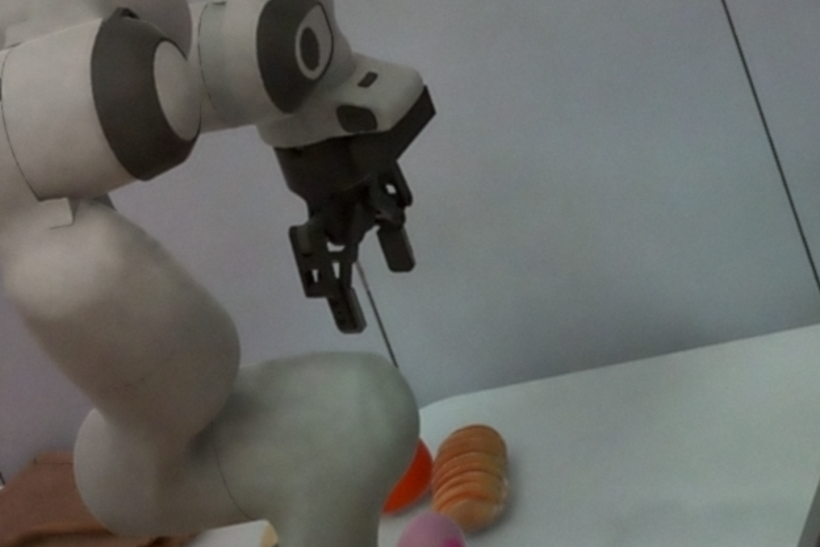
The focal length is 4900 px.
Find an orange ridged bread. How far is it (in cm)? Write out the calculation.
Pixel: (468, 455)
Edges: (432, 478), (509, 481)
Size in pixels = sqrt((509 - 432)^2 + (481 - 478)^2) = 77 px
Physical size ≈ 6.6 cm
Depth = focal length * physical size / size in pixels = 4900 * 6.6 / 77 = 420.0 cm
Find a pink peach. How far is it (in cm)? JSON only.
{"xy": [423, 543], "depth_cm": 391.6}
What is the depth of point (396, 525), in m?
4.083
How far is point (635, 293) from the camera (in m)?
4.190
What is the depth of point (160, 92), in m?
3.196
